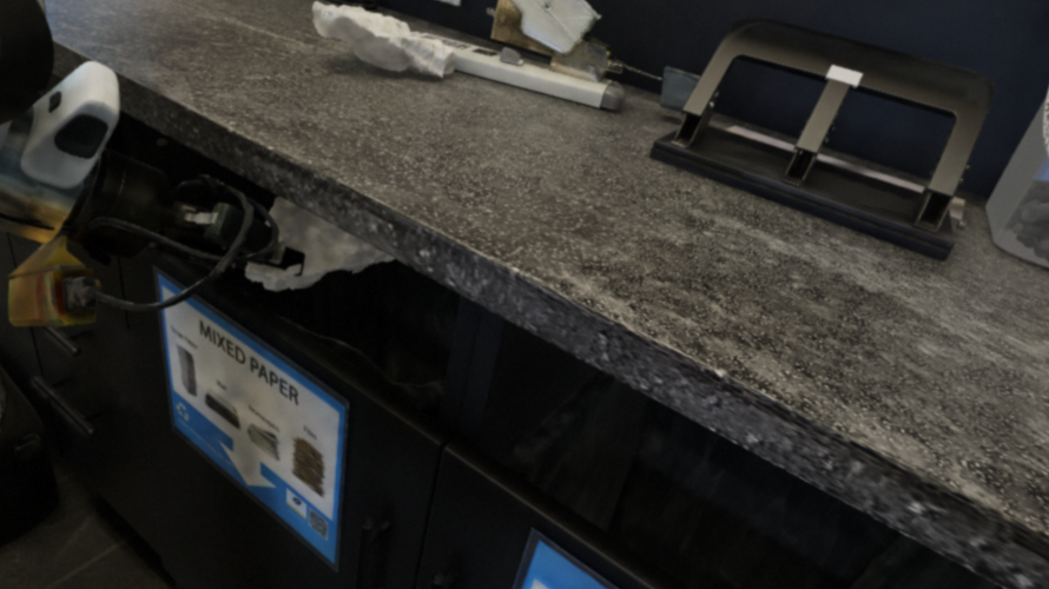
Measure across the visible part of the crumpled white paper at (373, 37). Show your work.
Real span ≈ 16.7 cm
Edges: (313, 18), (453, 64)
Span in pixels = √((453 − 313)² + (64 − 18)²) = 147 px
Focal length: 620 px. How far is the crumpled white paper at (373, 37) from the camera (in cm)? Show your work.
Depth = focal length × real span ÷ span in pixels = 620 × 16.7 ÷ 147 = 70.4 cm
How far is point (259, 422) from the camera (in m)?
0.62
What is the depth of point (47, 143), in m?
0.39
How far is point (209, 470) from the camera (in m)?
0.74
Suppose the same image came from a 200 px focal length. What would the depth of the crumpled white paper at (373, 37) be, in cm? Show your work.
Depth = focal length × real span ÷ span in pixels = 200 × 16.7 ÷ 147 = 22.7 cm
